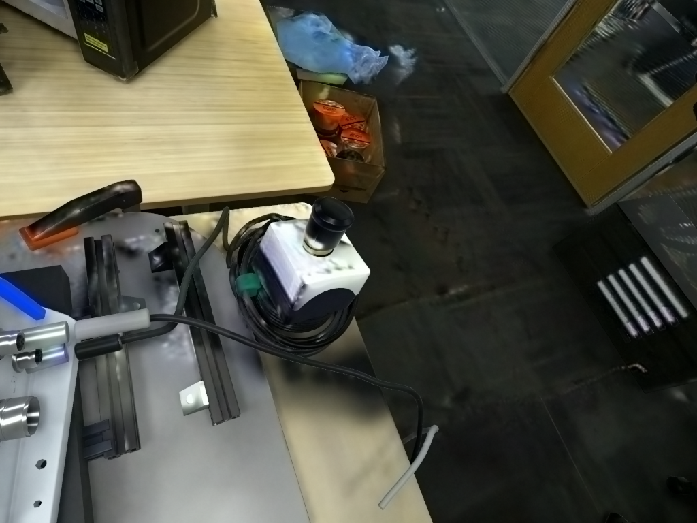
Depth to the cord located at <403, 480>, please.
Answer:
Approx. 12.2 inches
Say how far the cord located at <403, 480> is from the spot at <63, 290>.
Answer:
Approx. 12.1 inches
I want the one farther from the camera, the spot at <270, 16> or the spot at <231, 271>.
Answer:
The spot at <270, 16>
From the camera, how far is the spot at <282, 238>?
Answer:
Approx. 13.7 inches
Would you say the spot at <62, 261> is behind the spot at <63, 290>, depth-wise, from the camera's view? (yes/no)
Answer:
Yes
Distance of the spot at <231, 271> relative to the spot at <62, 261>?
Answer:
Approx. 5.9 inches
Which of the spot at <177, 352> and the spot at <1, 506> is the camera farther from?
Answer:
The spot at <177, 352>
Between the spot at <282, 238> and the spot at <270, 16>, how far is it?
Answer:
Approx. 73.1 inches
